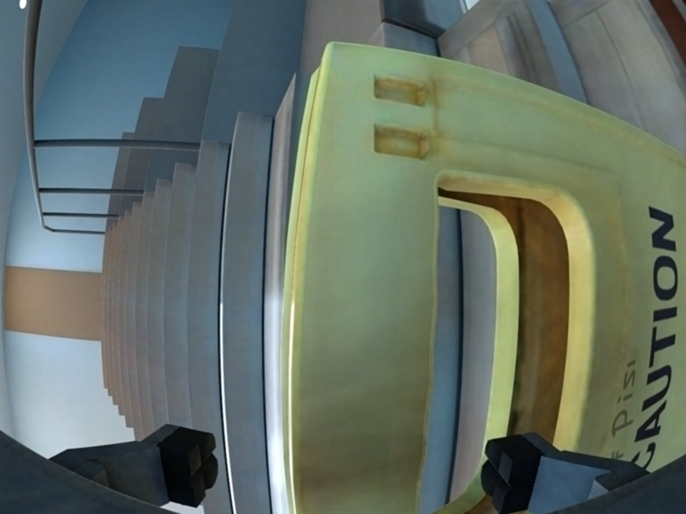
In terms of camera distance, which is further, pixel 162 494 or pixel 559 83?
pixel 559 83

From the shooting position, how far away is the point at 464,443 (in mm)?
599

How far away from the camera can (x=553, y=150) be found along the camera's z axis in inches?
3.75

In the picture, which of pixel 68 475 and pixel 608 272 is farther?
pixel 608 272

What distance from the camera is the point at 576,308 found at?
0.10 m

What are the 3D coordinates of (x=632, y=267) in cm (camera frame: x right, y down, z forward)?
(12.1, 0.5, 10.1)

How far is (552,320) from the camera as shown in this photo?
6.72 inches

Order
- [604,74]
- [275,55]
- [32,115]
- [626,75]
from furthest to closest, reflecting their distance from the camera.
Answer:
1. [275,55]
2. [32,115]
3. [604,74]
4. [626,75]

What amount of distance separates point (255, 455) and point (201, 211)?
39.56 inches

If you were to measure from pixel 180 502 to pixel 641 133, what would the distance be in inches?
9.33

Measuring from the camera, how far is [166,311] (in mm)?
1474

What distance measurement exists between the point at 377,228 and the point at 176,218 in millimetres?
1708

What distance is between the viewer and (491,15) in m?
0.55

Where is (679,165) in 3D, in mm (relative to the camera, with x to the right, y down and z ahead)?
(213, -58, 126)

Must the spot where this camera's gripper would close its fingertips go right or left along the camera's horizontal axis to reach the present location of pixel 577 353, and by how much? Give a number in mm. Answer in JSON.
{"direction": "right", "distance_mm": 83}

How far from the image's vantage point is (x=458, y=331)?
64.9 centimetres

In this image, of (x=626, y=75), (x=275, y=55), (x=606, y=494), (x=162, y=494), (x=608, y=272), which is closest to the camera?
(x=606, y=494)

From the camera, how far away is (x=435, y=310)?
0.258ft

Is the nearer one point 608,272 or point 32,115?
point 608,272

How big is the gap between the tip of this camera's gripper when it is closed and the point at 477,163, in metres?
0.09

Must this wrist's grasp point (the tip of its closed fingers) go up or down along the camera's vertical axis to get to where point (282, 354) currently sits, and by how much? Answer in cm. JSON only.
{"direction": "up", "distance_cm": 3.4}

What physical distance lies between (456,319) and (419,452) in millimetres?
619

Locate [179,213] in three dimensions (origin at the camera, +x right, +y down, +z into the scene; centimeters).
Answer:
(-84.0, -22.4, 154.8)

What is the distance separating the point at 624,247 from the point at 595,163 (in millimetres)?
36

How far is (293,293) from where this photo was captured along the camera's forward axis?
0.08 metres

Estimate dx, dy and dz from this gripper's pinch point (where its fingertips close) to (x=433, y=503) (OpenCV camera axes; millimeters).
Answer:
(205, 505, 510)

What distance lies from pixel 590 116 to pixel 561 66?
552 mm
